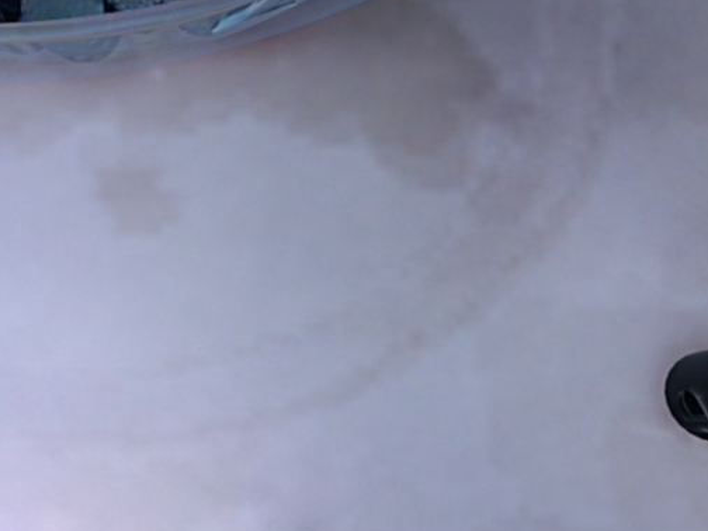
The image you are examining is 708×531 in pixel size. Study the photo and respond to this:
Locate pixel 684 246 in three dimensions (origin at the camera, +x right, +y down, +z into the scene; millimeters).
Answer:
(60, -2, 123)

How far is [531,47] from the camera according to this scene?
13.2 cm

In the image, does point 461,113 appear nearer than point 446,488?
No

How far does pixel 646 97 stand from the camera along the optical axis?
0.13m

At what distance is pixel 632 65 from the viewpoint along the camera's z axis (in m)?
0.13

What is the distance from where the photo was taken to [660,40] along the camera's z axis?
0.14 metres

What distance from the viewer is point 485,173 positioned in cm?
12.1

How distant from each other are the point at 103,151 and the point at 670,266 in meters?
0.11

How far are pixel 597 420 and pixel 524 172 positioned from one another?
50 millimetres

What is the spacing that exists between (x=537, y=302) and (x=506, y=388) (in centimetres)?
1.8

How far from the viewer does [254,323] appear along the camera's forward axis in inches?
3.98

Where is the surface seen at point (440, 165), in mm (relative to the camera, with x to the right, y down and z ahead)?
(15, -19, 119)

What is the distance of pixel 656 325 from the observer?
117 millimetres

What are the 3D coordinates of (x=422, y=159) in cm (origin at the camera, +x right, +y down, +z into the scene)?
(1.1, -2.0, 11.9)

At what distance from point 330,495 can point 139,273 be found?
55mm

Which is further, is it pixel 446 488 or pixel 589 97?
pixel 589 97

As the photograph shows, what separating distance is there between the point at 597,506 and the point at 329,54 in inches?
3.97

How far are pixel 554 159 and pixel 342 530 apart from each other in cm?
8.4

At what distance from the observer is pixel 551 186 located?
0.12m

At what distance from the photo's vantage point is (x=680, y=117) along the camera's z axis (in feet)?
0.43
